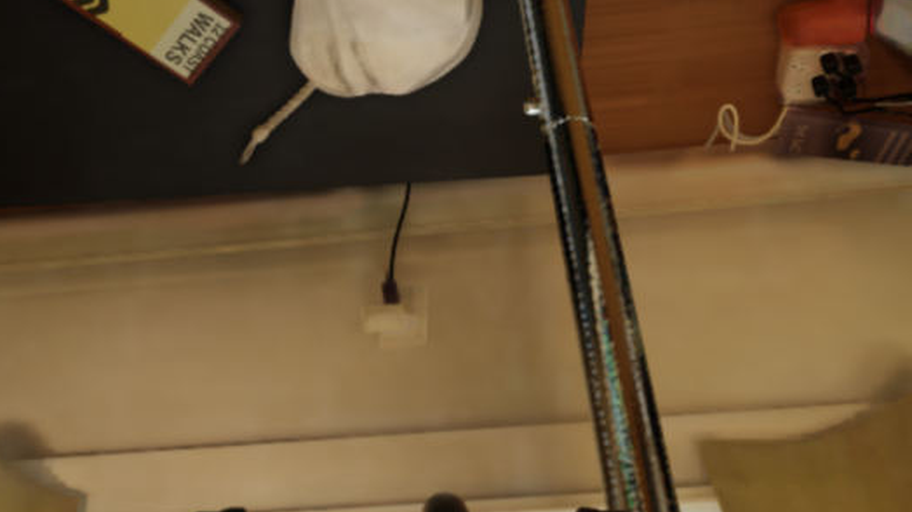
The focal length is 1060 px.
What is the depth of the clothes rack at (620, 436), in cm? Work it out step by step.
Physical span ≈ 2.5 cm
Edge pixels: (574, 326), (636, 313)
Span in the image = √((636 − 574)² + (326 − 313)²) = 63 px
Depth = focal length × physical span / span in the image = 1060 × 2.5 / 63 = 42.1 cm
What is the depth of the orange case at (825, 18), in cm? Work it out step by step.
Physical span ≈ 13.5 cm
Edge pixels: (778, 18), (866, 18)
Span in the image = 866 − 778 = 88 px
Depth = focal length × physical span / span in the image = 1060 × 13.5 / 88 = 162.6 cm
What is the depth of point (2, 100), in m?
1.27
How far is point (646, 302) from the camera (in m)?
1.68
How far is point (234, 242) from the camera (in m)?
1.86
